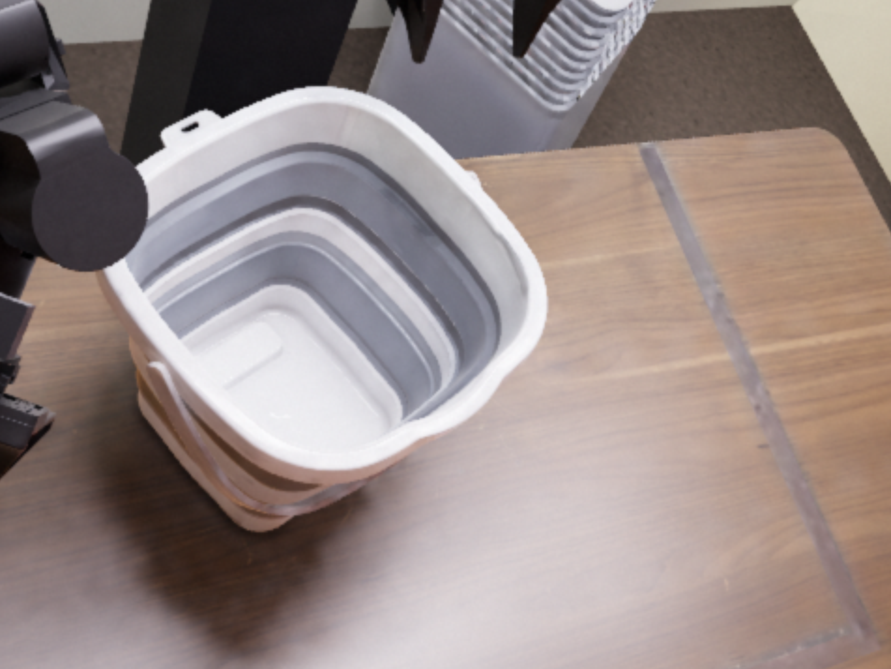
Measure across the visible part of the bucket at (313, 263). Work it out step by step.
True size ≈ 25.0 cm
Edge pixels: (138, 386), (477, 174)
Size in the image = √((477 − 138)² + (386 − 174)²) = 400 px
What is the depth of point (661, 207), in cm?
125.2
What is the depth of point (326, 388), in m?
1.032
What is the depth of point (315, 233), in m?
1.004
